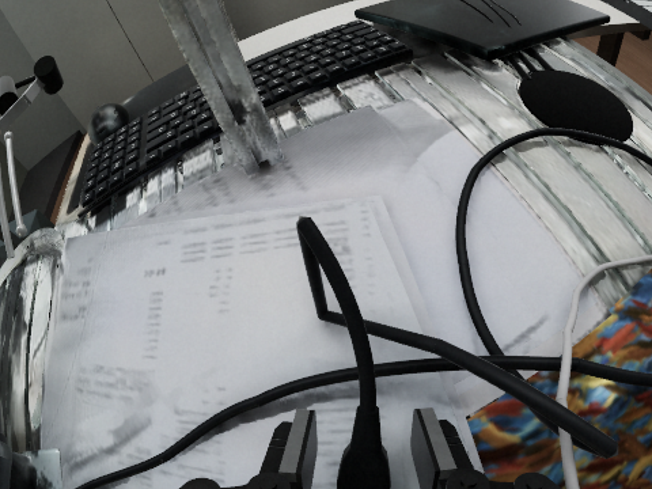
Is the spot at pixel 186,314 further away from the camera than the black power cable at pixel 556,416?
Yes

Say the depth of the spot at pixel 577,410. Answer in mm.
119 millimetres

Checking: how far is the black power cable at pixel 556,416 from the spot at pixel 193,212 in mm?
247 millimetres

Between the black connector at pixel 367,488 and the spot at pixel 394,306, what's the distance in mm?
88 millimetres

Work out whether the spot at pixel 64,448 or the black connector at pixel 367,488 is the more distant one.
The spot at pixel 64,448

